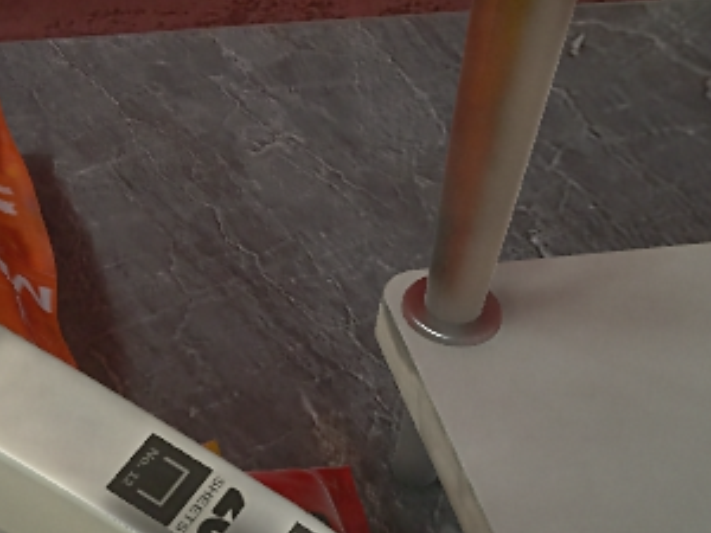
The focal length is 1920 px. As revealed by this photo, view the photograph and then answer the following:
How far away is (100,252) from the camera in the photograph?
653 millimetres

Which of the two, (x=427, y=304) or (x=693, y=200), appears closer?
(x=427, y=304)

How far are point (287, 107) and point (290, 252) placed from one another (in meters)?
0.086

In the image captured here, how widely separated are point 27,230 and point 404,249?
0.143 metres

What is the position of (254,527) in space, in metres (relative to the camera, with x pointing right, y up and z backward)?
(-0.017, -0.044, -0.322)

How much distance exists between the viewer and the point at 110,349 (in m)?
0.617

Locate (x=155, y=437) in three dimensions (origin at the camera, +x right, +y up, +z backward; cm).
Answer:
(-3.4, -2.9, -33.0)

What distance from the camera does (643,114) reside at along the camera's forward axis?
2.500 feet

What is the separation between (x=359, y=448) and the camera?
0.600 meters

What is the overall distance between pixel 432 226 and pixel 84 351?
0.143m

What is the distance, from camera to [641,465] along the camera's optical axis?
51.8cm

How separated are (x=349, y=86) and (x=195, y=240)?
116 millimetres

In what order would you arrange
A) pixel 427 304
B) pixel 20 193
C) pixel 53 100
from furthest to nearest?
pixel 53 100, pixel 20 193, pixel 427 304

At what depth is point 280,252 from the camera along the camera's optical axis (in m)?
0.667

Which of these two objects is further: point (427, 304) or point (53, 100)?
point (53, 100)

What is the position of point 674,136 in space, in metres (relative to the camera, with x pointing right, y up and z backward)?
(0.122, 0.050, -0.754)

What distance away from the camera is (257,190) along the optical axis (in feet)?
2.268

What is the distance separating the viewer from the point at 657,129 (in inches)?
29.76

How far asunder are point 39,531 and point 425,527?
0.868 ft

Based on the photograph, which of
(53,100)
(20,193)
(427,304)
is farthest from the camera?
(53,100)

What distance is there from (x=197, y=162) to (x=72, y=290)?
0.282 feet

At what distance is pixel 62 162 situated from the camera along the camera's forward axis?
68.8cm
